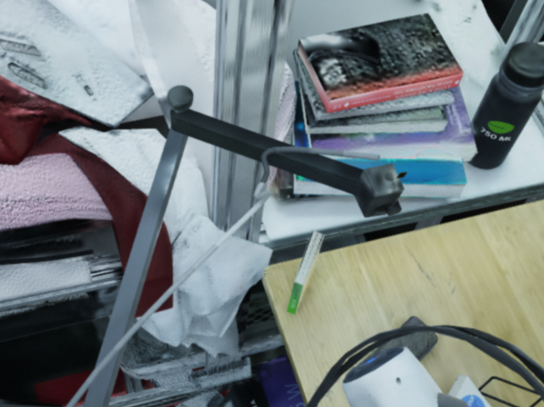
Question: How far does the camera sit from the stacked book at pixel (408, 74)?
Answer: The z-distance from the camera to the stacked book at pixel (408, 74) is 119.8 cm.

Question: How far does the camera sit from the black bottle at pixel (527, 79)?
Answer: The z-distance from the camera to the black bottle at pixel (527, 79) is 113.1 cm.

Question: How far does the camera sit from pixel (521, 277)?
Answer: The z-distance from the camera to pixel (521, 277) is 113.7 cm.

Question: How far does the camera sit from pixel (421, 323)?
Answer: The z-distance from the camera to pixel (421, 323) is 104.8 cm.

